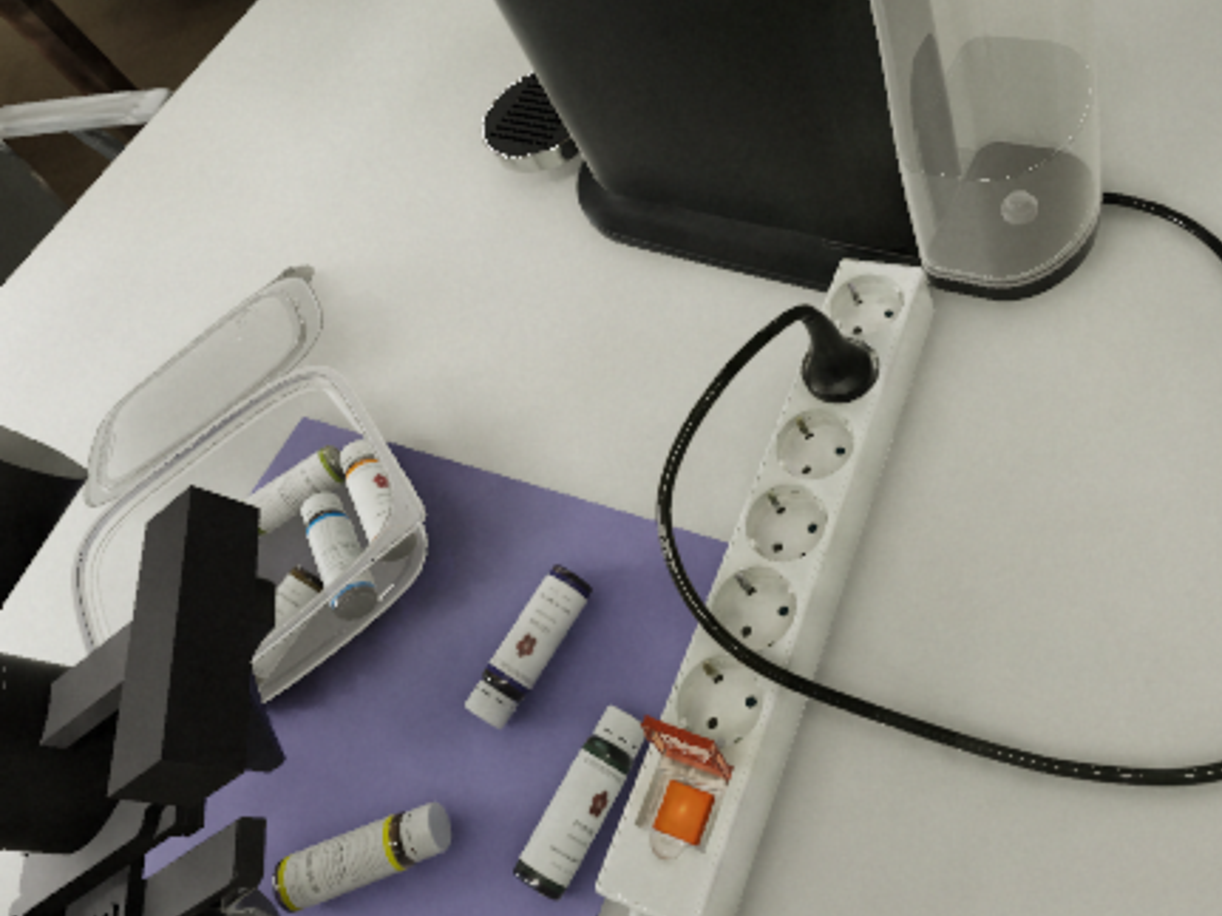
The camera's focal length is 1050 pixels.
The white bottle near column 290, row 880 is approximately 2.3 centimetres in width.
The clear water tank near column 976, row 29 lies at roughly 42.3 centimetres from the camera.
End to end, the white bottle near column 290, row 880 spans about 6.4 centimetres.
